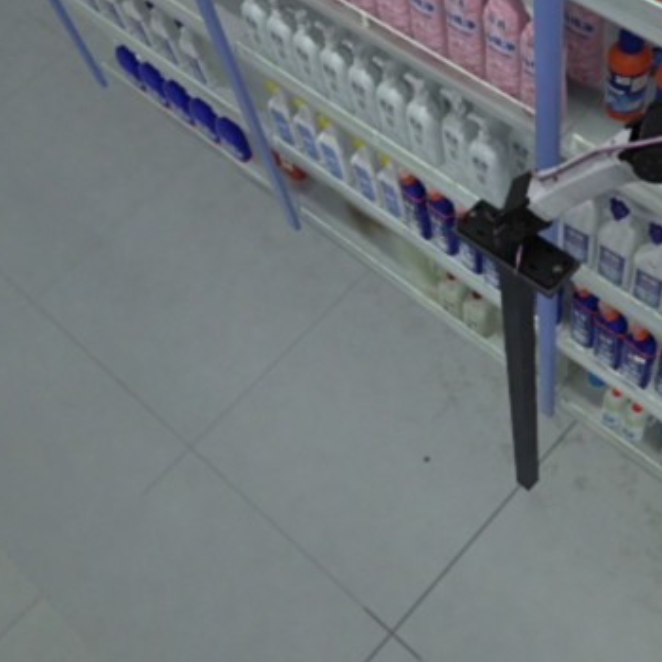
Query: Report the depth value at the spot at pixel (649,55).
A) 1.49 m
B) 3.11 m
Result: A
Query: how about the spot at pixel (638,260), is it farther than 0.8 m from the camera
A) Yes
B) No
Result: A
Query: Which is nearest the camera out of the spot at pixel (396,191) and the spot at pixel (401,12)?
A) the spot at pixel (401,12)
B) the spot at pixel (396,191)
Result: A
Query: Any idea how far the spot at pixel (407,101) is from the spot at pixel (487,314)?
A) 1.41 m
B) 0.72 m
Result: B
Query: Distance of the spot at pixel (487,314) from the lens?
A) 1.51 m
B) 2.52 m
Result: B
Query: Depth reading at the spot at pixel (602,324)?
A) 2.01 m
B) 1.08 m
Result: A
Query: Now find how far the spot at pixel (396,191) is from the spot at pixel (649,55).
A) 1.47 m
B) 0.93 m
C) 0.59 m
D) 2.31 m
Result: B
